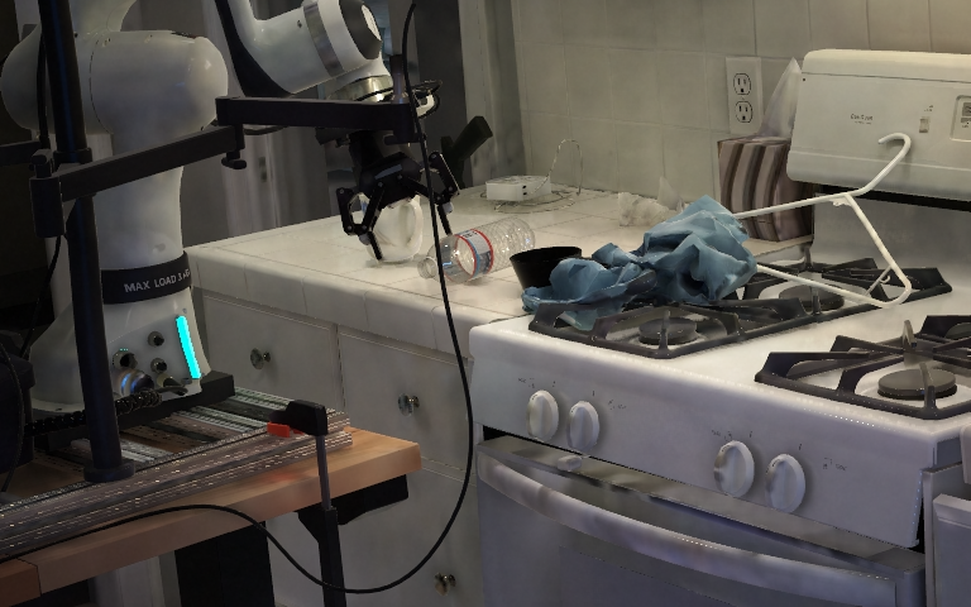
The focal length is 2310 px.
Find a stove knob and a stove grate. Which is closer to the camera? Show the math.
Stove knob: pixel (785, 473), depth ≈ 226.5 cm
Stove grate: pixel (783, 320), depth ≈ 264.6 cm
Compare the depths: 226.5 < 264.6
Closer to the camera: stove knob
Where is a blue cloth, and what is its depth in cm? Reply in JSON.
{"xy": [684, 257], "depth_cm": 267.5}
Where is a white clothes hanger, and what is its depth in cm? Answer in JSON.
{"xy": [842, 199], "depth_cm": 280.1}
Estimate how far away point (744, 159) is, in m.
3.08
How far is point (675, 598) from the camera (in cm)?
246.8
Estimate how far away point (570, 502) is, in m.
2.53
